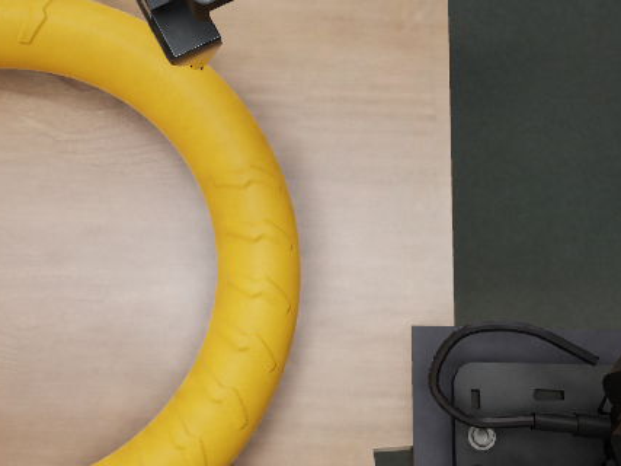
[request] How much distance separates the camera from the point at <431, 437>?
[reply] roughly 549 mm
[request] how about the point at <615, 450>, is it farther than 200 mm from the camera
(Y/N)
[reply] Y
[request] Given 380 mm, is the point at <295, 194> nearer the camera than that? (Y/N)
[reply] N
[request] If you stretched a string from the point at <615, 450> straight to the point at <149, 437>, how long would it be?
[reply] roughly 198 mm
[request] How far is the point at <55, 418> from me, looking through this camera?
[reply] roughly 545 mm
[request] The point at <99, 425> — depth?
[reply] roughly 545 mm
